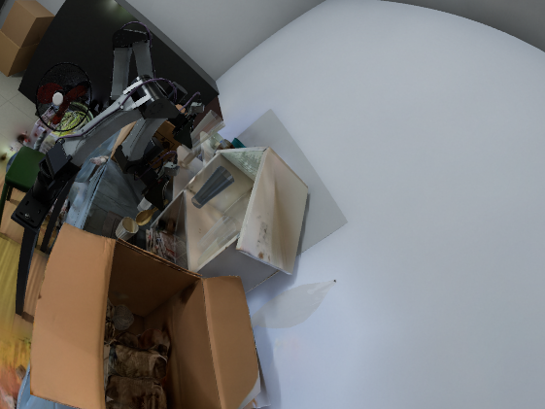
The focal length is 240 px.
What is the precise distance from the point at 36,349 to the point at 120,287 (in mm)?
392

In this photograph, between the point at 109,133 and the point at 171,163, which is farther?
the point at 171,163

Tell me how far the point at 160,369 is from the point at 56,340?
1.095 feet

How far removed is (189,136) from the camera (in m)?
0.840

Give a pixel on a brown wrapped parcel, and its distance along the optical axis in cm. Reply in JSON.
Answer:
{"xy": [145, 401], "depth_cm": 38.5}

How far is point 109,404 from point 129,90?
0.720m

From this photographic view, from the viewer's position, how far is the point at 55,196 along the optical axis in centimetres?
45.5

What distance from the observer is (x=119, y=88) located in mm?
680

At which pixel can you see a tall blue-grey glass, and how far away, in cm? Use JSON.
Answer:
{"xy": [207, 194], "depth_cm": 86.7}

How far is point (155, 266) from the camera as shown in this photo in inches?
20.24

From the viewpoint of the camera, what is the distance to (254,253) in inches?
22.90

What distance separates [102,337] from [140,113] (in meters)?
0.457

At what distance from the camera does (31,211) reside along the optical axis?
1.190ft

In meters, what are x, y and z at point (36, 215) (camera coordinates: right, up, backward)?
(-0.549, -0.017, -0.372)

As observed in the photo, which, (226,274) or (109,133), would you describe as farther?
(226,274)

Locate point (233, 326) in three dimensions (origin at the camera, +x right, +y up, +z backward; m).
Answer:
(-0.090, -0.280, -0.501)

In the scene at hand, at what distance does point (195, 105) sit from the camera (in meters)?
0.786

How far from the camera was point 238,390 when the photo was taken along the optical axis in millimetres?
396

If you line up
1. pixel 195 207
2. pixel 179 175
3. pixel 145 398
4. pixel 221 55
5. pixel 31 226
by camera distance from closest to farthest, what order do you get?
pixel 31 226, pixel 145 398, pixel 195 207, pixel 179 175, pixel 221 55
